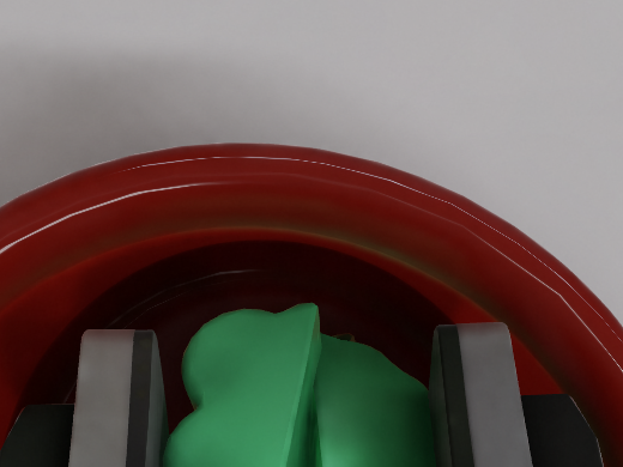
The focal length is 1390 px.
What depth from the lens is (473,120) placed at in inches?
8.35

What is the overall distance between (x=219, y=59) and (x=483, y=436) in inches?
4.34

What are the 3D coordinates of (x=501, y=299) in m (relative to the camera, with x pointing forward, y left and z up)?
(0.131, -0.018, -0.006)

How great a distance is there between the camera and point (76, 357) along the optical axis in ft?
0.680

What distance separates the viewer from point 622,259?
21.2 centimetres

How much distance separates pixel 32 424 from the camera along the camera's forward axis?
0.120 metres

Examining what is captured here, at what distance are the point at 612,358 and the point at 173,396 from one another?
0.307 ft

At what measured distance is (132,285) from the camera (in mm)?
206

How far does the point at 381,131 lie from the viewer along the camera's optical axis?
212 millimetres

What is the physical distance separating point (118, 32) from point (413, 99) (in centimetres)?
4.6

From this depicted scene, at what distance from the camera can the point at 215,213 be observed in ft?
0.432

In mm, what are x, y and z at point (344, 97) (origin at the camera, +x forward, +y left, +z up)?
(212, -5, 21)

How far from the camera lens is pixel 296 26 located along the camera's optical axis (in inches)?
8.35

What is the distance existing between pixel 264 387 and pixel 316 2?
0.098 metres

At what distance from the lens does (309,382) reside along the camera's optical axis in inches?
5.15

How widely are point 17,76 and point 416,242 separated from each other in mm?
101

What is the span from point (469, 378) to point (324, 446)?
0.053ft

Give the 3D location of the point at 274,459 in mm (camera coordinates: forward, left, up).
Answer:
(123, 3, -20)
